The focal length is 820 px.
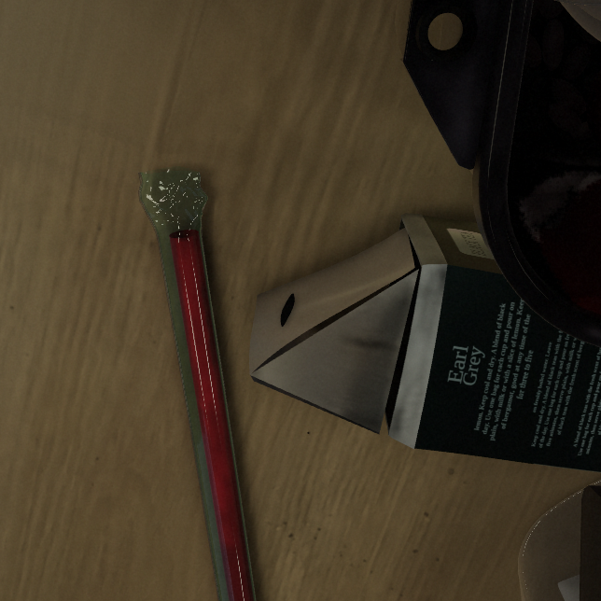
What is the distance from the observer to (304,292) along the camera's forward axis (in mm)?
317

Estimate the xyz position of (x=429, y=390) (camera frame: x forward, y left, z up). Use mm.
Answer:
(285, -45, -31)

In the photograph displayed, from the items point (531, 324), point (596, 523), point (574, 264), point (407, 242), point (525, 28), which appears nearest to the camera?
point (596, 523)

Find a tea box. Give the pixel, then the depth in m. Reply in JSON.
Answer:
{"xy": [459, 391], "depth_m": 0.284}

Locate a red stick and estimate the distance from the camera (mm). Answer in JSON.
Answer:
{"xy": [188, 286], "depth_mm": 325}

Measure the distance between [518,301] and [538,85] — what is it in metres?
0.09

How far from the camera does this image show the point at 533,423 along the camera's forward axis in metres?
0.29

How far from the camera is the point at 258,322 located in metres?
0.31

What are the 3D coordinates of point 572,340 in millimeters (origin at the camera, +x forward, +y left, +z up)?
(274, -92, -13)

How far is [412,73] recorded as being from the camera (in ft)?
0.49

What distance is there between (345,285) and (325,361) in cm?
3.2

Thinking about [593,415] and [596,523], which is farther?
[593,415]

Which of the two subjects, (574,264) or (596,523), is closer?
(596,523)

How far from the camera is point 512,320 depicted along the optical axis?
0.897 ft

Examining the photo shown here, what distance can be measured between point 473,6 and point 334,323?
0.15 meters

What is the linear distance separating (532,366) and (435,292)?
0.04m

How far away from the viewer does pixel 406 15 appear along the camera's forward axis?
15.3 cm

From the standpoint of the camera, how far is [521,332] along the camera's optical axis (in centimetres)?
27.5

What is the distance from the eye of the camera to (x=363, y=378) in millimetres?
286
